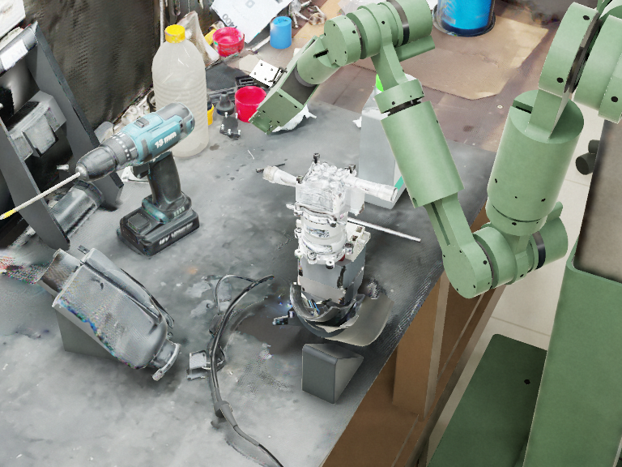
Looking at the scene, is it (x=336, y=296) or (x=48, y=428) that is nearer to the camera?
(x=48, y=428)

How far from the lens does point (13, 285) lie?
171.5cm

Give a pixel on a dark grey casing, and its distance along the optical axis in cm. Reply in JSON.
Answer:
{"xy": [108, 320], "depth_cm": 152.0}

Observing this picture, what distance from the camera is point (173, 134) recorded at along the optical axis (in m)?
1.681

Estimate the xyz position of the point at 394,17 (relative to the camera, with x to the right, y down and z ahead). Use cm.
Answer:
(9.5, -24.6, 138.2)

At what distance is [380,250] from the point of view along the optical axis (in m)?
1.779

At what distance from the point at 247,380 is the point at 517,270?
40.6cm

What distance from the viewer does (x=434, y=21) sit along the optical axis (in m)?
2.223

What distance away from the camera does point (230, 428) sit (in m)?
1.533

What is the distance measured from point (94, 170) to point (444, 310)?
79.2 cm

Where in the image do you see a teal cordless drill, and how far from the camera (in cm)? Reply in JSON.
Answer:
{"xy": [168, 124], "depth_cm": 167.4}

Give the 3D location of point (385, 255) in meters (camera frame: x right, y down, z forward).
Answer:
(0.108, 0.032, 1.770)

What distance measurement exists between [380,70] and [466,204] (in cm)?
49.8

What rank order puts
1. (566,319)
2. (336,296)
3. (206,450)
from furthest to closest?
(566,319)
(336,296)
(206,450)

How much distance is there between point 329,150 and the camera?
6.401 ft

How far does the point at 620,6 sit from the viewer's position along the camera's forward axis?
1.174 metres

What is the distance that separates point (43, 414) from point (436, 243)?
24.45 inches

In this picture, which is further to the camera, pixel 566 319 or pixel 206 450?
pixel 566 319

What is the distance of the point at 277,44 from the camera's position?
2.161 meters
